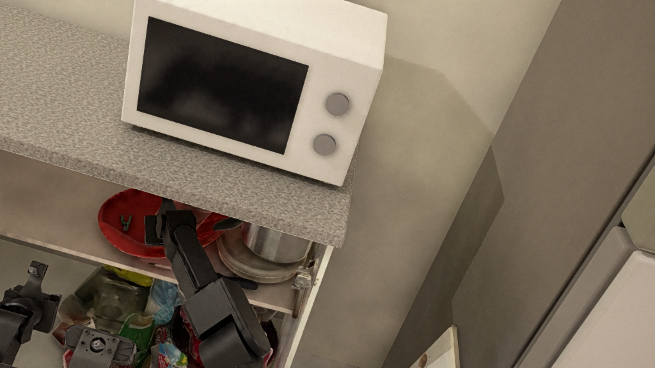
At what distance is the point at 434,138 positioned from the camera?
1.63 metres

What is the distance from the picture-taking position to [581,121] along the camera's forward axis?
1.05m

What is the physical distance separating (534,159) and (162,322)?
3.663ft

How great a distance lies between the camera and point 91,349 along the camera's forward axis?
83.7 centimetres

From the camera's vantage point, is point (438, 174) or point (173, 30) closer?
point (173, 30)

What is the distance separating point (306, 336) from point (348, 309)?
193 millimetres

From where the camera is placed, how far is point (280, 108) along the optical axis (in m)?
1.18

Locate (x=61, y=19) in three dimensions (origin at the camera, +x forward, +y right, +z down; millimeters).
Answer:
(1570, -672, -417)

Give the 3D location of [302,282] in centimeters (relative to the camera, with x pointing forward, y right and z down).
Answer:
(122.8, -5.0, 19.6)

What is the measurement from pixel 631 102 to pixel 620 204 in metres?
0.16

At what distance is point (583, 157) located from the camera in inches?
39.33

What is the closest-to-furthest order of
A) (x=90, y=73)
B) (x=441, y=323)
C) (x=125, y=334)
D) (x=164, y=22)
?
(x=164, y=22) → (x=90, y=73) → (x=441, y=323) → (x=125, y=334)

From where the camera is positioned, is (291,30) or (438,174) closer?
(291,30)

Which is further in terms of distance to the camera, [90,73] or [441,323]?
[441,323]

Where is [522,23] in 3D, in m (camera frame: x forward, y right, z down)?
(1.453, 0.456, -0.375)

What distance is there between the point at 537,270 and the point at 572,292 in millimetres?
136

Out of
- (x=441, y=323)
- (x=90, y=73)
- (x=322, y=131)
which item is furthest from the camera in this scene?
(x=441, y=323)

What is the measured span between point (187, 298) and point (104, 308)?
1.917ft

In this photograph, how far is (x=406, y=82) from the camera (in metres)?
1.56

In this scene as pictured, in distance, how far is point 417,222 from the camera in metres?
1.77

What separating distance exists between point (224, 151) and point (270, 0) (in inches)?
12.61

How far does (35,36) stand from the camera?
1.46m

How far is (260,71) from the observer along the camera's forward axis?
44.90 inches
